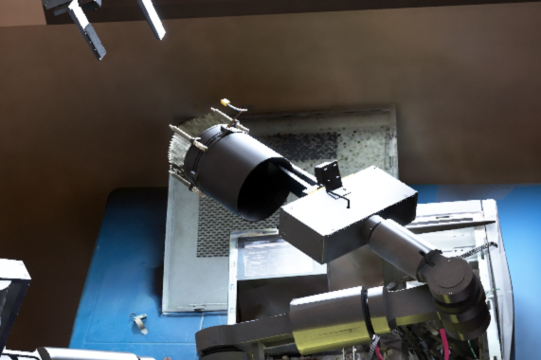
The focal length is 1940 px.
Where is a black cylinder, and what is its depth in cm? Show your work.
Location: (238, 164)
Opposite edges: (201, 196), (249, 134)
Size in the image = sqrt((249 - 201)**2 + (196 - 134)**2) = 78 px
Real size ~ 10.4 cm
Depth = focal length * real size / size in the image = 1940 * 10.4 / 78 = 258.7 cm
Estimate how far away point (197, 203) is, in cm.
308.8
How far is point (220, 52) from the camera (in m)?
3.079
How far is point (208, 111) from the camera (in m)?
3.157
